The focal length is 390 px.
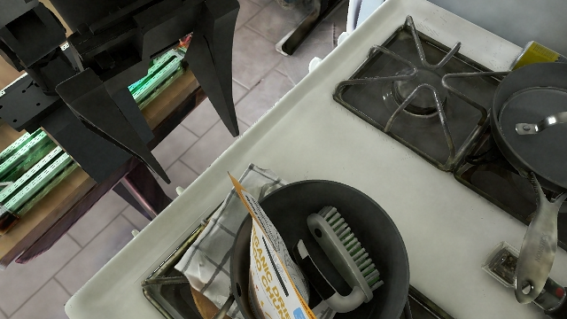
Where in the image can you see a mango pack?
(287, 297)

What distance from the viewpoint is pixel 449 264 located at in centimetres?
49.6

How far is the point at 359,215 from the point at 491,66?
0.415 m

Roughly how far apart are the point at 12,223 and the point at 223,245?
0.488 meters

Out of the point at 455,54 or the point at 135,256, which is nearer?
the point at 135,256

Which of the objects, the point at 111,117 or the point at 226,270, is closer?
the point at 111,117

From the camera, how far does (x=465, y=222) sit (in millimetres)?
523

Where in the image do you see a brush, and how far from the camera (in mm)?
[330, 232], 411 mm

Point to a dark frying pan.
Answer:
(542, 256)

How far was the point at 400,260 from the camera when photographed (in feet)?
1.228

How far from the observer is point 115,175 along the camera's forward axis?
2.705ft

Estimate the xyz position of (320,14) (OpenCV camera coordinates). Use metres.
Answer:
(0.186, -0.733, 1.969)

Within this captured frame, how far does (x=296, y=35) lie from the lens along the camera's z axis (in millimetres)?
1901

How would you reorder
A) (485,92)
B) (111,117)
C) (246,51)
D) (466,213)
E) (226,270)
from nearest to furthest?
(111,117)
(226,270)
(466,213)
(485,92)
(246,51)

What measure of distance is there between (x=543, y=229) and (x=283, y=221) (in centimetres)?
27.2

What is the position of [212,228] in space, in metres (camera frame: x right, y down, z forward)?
(-0.084, 0.081, 0.458)

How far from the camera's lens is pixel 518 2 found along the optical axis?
2.127 ft

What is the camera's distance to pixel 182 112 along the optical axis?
2.973 ft

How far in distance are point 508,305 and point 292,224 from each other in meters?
0.282

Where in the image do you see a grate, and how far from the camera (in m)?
(446, 130), 0.550 m

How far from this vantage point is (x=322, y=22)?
200.2 cm
